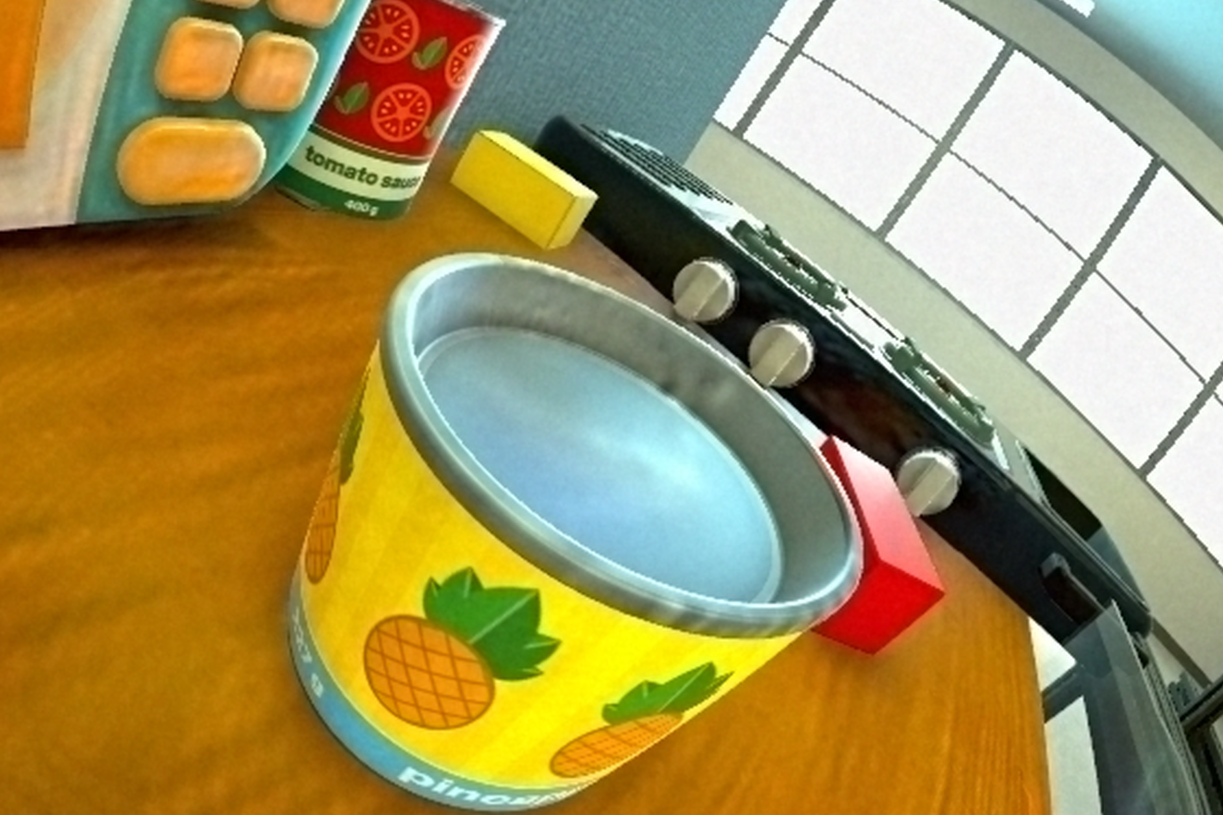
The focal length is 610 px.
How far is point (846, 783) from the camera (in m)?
0.106
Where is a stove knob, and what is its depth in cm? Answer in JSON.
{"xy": [929, 487], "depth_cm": 24.5}
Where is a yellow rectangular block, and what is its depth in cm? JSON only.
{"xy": [498, 160], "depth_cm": 26.3}
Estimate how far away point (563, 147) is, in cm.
33.1
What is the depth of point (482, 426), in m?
0.067
